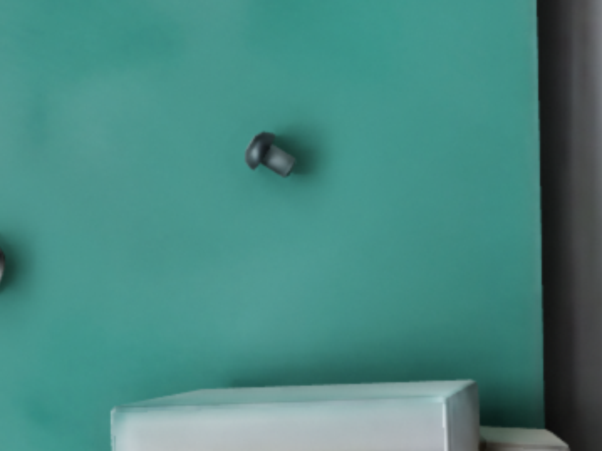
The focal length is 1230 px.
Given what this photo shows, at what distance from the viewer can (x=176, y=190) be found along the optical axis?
0.498ft

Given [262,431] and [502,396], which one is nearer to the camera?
[262,431]

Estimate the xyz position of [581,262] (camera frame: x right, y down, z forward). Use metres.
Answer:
(0.035, 0.005, 0.156)

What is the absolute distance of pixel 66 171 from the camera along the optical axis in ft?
0.496

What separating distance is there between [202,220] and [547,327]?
45mm

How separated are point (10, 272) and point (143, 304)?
17 mm

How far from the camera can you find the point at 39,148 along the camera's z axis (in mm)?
151

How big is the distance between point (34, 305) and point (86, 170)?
0.059ft

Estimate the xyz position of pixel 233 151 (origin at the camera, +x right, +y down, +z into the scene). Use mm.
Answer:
(-8, -9, 152)

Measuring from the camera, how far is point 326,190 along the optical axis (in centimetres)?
15.2

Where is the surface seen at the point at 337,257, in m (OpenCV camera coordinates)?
(0.005, 0.004, 0.153)

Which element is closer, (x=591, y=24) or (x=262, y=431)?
(x=262, y=431)

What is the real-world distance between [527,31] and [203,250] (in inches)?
1.88

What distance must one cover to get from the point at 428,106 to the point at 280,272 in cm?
2.7

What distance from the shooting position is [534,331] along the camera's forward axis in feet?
0.504

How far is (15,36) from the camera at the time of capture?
15.1 cm

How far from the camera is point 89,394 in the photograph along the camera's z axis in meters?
0.152

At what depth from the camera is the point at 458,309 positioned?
0.153 meters

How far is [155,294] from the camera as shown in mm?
152

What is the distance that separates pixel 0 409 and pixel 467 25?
0.075 meters
